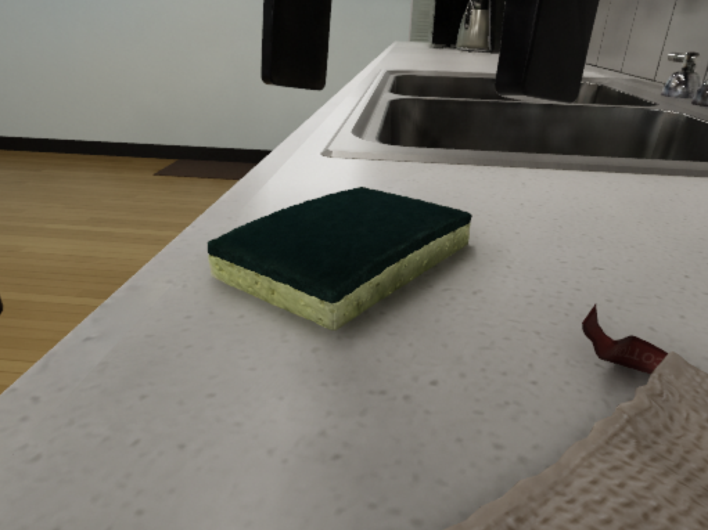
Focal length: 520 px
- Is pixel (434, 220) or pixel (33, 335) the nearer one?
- pixel (434, 220)
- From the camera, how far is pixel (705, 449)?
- 13.4 cm
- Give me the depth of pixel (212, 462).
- 12.9 cm
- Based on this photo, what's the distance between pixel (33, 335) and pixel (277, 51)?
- 185.5 cm
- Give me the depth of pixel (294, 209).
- 24.6 cm
